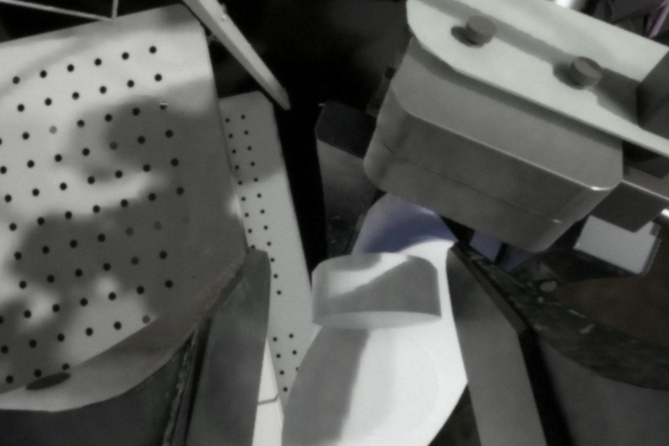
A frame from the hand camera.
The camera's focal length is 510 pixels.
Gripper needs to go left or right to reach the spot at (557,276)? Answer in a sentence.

The lateral correction needed for the spot at (557,276) is to the right.

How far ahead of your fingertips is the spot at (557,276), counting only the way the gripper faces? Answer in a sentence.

The fingertips would come level with the spot at (557,276) after a forward move of 0.3 in.

